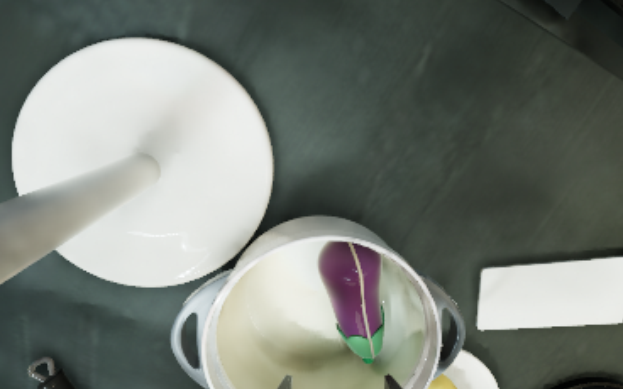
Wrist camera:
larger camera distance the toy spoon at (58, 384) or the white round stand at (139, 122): The toy spoon
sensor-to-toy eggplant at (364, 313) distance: 22 centimetres
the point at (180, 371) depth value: 26 centimetres
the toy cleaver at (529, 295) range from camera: 25 centimetres
